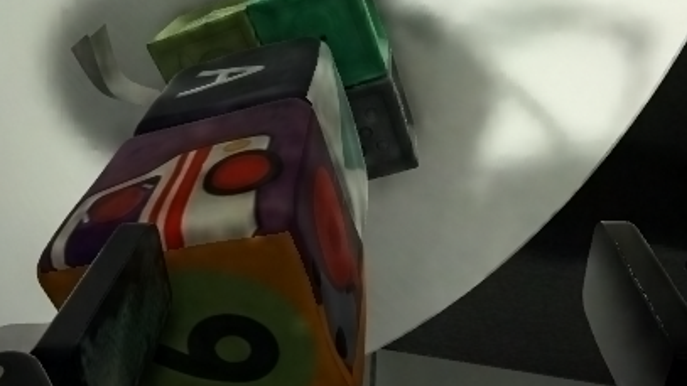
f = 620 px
1. my fingertips and the spot at (360, 272): how far apart? Report lengths in centimetres.
10.2
